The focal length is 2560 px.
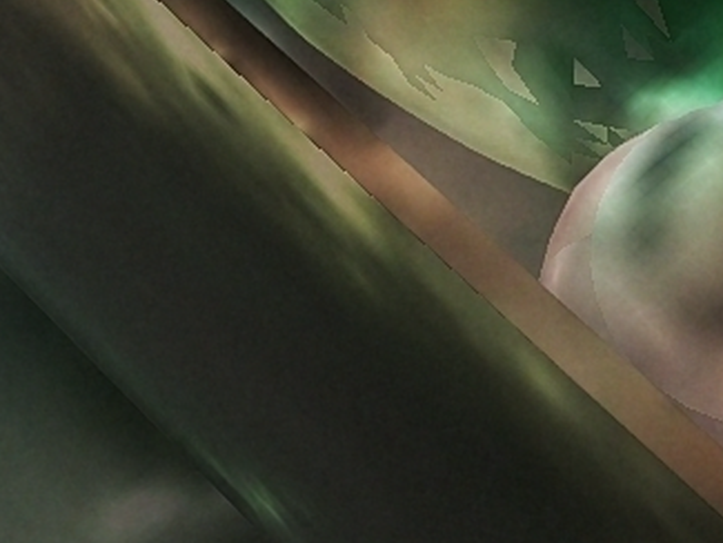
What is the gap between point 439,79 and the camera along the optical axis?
0.881 feet

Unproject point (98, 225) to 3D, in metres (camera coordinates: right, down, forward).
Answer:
(-0.041, -0.007, 0.402)

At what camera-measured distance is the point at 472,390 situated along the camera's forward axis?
275 mm

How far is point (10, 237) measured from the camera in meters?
0.504

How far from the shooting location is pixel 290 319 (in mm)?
329

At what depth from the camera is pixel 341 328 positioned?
307mm

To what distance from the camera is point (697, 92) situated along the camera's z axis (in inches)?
10.12

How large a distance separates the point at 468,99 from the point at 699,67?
25mm

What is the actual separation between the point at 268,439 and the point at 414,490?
78 mm

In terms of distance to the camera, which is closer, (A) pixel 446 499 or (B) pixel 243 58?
(B) pixel 243 58

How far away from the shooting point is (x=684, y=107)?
0.844 ft

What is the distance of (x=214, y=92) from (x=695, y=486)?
0.071m

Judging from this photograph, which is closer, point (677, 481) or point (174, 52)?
point (677, 481)

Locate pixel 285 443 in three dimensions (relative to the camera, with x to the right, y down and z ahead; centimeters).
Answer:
(-1.2, 2.7, 40.9)

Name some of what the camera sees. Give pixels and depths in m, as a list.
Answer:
- green packet (499, 1): 0.265 m

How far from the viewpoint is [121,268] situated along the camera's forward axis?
415mm

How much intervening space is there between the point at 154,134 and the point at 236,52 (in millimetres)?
57

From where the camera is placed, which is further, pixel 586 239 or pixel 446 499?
pixel 446 499
